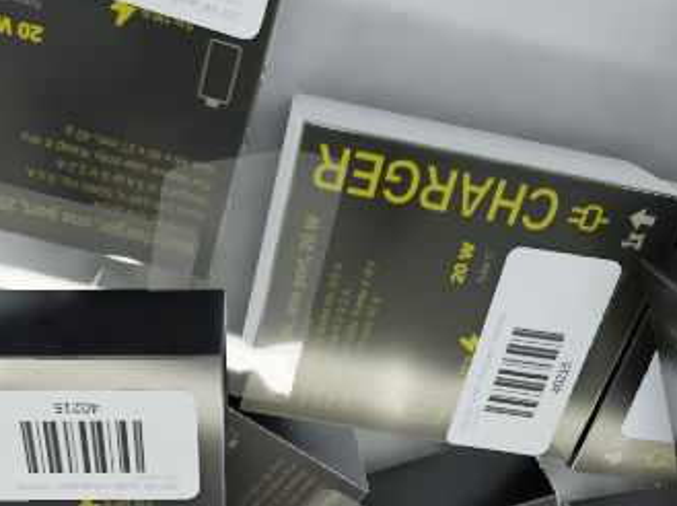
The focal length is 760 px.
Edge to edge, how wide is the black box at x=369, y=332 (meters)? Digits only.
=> 0.077
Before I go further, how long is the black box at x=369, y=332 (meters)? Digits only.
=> 0.116
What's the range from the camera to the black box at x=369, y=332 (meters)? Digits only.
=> 0.184
